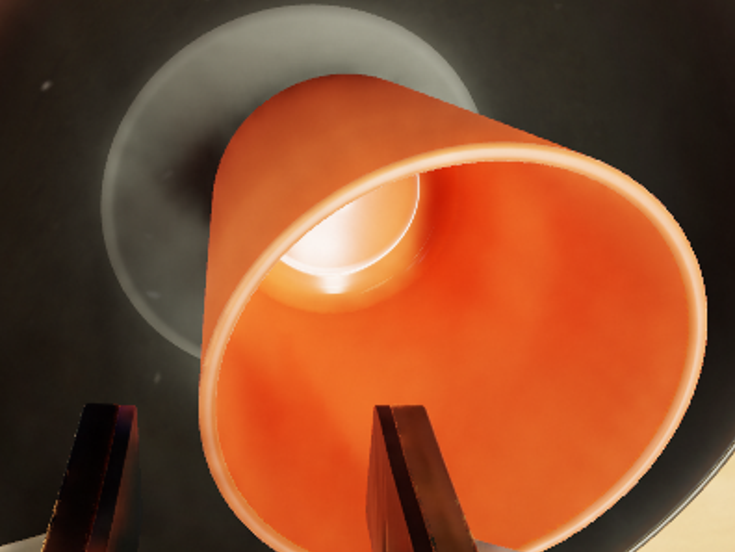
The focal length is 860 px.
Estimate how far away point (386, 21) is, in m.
0.187
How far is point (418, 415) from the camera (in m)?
0.116
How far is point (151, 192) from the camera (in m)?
0.197
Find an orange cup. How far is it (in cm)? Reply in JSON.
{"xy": [455, 305], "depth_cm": 19.0}
